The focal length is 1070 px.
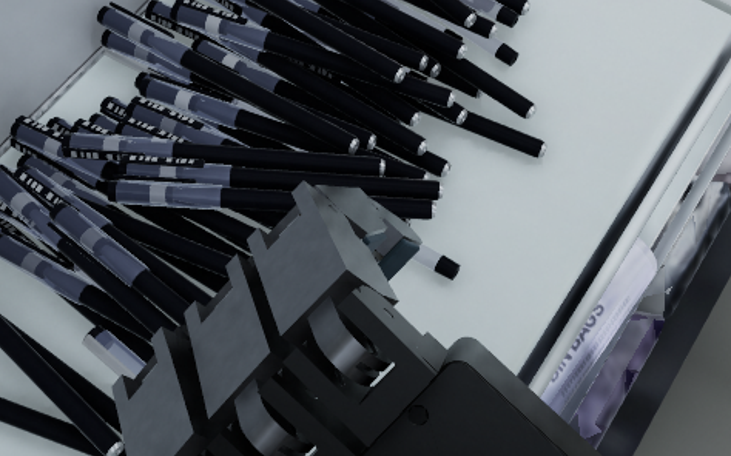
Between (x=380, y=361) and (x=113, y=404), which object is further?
(x=113, y=404)

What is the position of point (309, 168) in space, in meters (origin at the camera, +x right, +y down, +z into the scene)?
(-0.026, -0.028, 0.503)

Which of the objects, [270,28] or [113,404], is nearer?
[113,404]

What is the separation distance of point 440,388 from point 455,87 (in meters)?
0.301

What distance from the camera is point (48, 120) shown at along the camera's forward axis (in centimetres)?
53.3

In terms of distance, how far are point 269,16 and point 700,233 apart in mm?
796

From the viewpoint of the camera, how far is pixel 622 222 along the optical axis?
526 millimetres

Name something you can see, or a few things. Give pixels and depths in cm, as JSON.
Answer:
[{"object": "black pen", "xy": [145, 315], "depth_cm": 46.4}]

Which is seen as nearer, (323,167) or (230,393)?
(230,393)

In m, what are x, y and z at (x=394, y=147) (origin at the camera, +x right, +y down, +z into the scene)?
(0.014, -0.040, 0.531)

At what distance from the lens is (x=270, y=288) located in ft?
1.020

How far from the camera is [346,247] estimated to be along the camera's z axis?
30.7 centimetres

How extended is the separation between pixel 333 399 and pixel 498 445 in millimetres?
45

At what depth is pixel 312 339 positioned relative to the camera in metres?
0.292

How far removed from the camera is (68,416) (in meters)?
0.454

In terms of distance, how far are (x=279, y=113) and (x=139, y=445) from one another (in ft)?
0.771

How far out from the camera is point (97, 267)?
47.4cm

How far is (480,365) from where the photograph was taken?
28.2 centimetres
